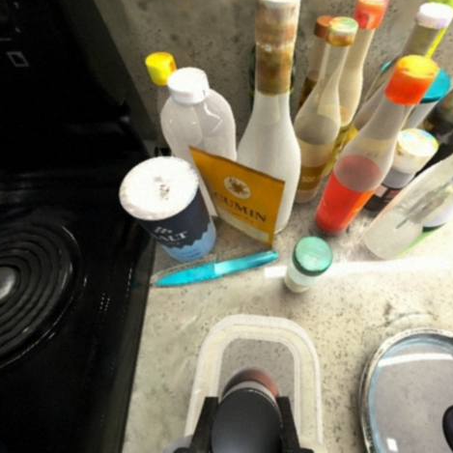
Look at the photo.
how far left-right is the spray bottle at x=420, y=195 relative to the hand
A. right by 19 centimetres B. left by 19 centimetres
=> A.
sideways offset the bottle at x=367, y=167 vs gripper
A. right by 12 centimetres B. left by 12 centimetres
=> A.
Along the approach axis, how far is the bottle at x=367, y=167 ahead of the jaws?
A. 9 centimetres B. 19 centimetres
=> A.
